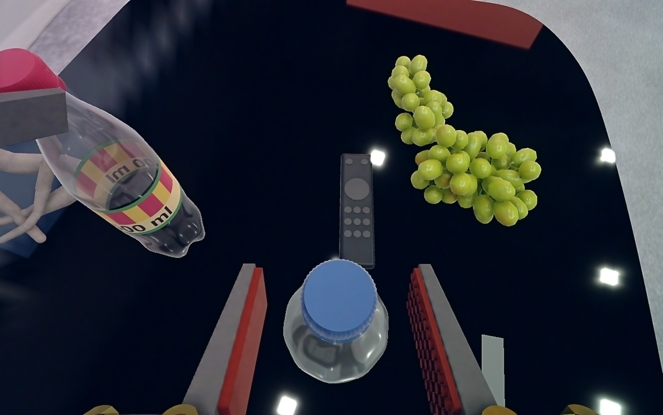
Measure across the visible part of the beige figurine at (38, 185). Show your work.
Real span: about 9.8 cm
Edge pixels: (38, 154), (38, 242)
Span in pixels = 242 - 154 = 88 px
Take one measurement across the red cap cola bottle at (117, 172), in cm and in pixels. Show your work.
Real span: about 6.4 cm
Edge pixels: (92, 210), (142, 138)
Span in pixels = sqrt((142 - 92)^2 + (210 - 138)^2) = 88 px
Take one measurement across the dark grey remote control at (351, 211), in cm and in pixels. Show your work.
Real span: about 3.7 cm
Edge pixels: (339, 211), (373, 211)
Span in pixels = 373 - 339 = 34 px
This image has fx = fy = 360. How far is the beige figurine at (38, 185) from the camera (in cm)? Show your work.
Distance from the camera = focal length * real span / span in pixels = 360 * 9.8 / 88 = 40.1 cm
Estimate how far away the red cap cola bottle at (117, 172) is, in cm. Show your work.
Distance from the camera = focal length * real span / span in pixels = 360 * 6.4 / 88 = 26.2 cm
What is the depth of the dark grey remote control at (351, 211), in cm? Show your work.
Distance from the camera = focal length * real span / span in pixels = 360 * 3.7 / 34 = 39.2 cm
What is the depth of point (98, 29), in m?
1.075
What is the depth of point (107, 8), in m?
1.114
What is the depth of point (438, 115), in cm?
40.1
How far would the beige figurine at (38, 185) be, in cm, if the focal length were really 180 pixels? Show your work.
Distance from the camera = focal length * real span / span in pixels = 180 * 9.8 / 88 = 20.0 cm
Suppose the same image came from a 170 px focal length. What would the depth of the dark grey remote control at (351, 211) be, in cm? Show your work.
Distance from the camera = focal length * real span / span in pixels = 170 * 3.7 / 34 = 18.5 cm
